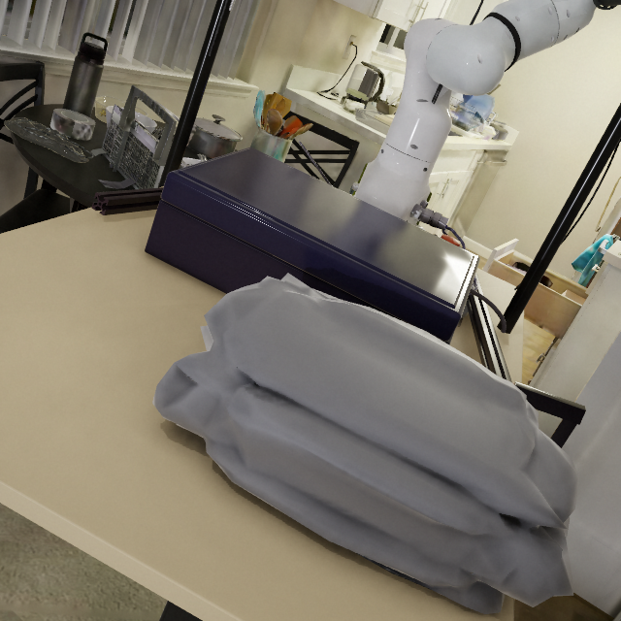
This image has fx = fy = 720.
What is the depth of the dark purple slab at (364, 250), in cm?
96.6
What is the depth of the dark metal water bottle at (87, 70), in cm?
215.1
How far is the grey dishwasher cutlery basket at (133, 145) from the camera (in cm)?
200.8
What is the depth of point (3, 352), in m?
0.671
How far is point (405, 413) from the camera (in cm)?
63.7
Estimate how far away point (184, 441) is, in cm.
66.0
